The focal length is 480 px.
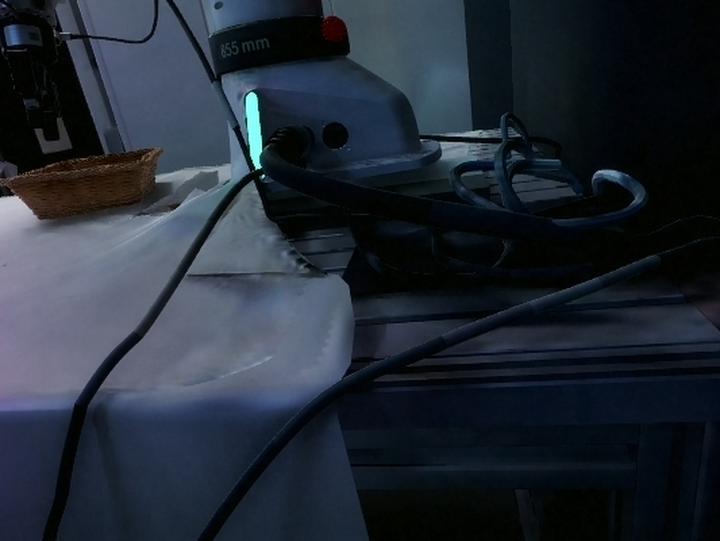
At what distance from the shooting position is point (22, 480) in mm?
239

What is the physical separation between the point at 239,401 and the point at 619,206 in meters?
0.310

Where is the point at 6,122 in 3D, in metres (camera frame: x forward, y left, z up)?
(2.266, 1.683, 0.703)

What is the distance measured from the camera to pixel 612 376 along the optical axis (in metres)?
0.190

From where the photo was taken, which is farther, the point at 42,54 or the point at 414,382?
the point at 42,54

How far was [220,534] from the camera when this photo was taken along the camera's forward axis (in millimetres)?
226

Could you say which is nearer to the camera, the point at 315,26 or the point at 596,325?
the point at 596,325

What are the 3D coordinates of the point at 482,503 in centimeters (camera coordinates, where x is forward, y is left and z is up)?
(102.5, -26.3, -49.8)

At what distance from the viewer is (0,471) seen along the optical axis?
239mm

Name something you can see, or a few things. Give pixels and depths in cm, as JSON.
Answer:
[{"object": "brown wicker basket", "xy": [126, 168], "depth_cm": 66.4}]

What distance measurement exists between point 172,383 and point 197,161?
1554 mm

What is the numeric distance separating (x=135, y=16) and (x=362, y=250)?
156.6 centimetres

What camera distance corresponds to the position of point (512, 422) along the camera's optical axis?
20.4cm

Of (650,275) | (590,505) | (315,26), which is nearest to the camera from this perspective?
(650,275)

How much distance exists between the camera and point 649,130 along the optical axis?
36.7 cm

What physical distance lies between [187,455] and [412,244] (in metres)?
0.201

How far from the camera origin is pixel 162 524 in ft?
0.765

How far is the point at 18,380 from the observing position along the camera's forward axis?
0.245 metres
